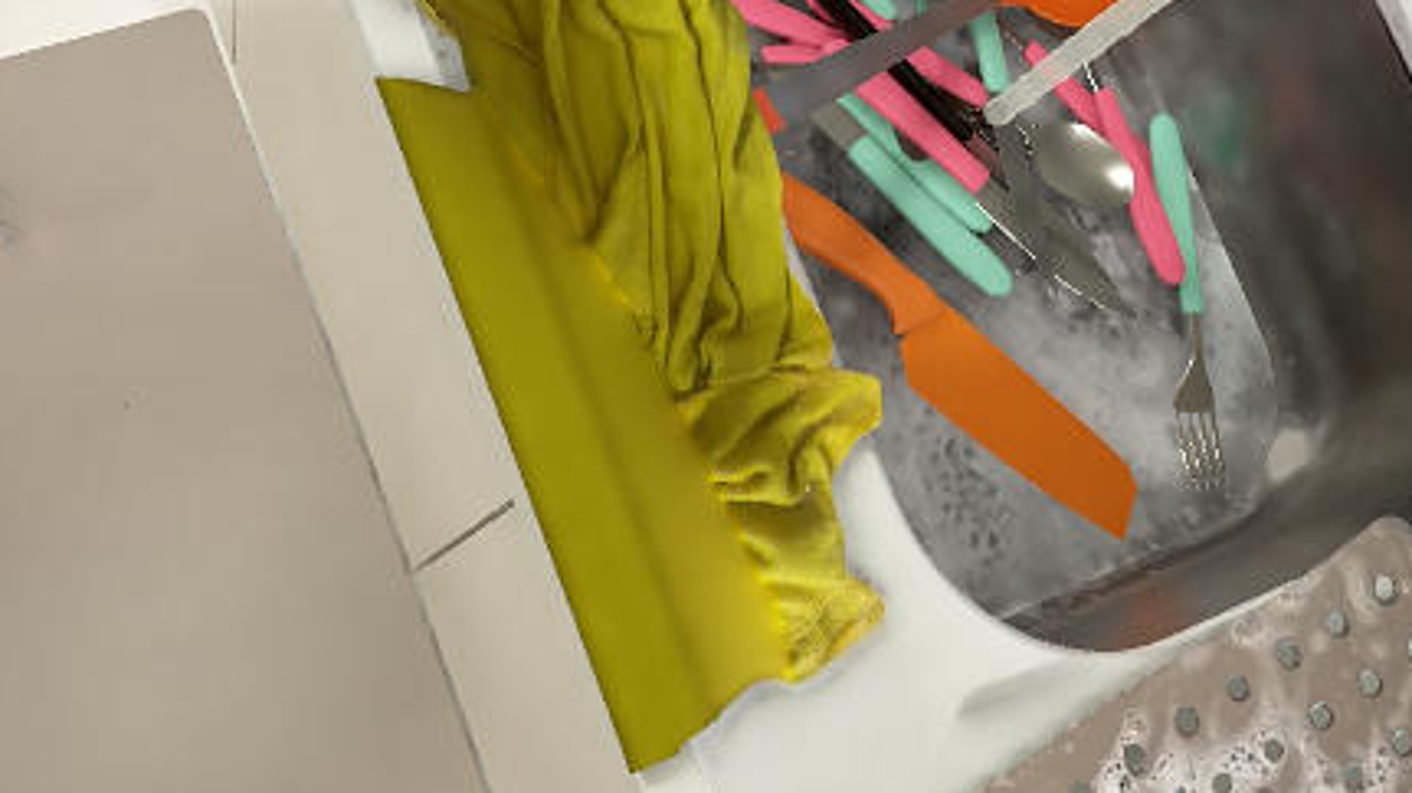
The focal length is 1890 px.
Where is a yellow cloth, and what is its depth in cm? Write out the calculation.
Pixel: (588, 224)
Opposite edges: (475, 352), (782, 238)
Size in pixels = √((782 − 475)² + (352 − 238)²) = 327 px
Physical size ≈ 12.7 cm
Depth = focal length × physical size ÷ size in pixels = 1890 × 12.7 ÷ 327 = 73.4 cm
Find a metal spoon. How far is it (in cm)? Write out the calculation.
Pixel: (1066, 152)
Opposite edges: (1025, 136), (1133, 189)
Size in pixels = √((1133 − 1025)² + (189 − 136)²) = 120 px
Physical size ≈ 6.4 cm
Depth = focal length × physical size ÷ size in pixels = 1890 × 6.4 ÷ 120 = 100.8 cm
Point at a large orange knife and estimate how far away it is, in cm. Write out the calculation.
Pixel: (1053, 444)
Opposite edges: (918, 393), (976, 328)
Size in pixels = √((976 − 918)² + (393 − 328)²) = 87 px
Physical size ≈ 4.5 cm
Depth = focal length × physical size ÷ size in pixels = 1890 × 4.5 ÷ 87 = 97.8 cm
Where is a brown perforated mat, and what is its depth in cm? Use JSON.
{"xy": [1161, 774], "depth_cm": 73.3}
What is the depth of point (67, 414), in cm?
150.1
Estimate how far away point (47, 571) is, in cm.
147.1
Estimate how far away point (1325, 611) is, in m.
0.770
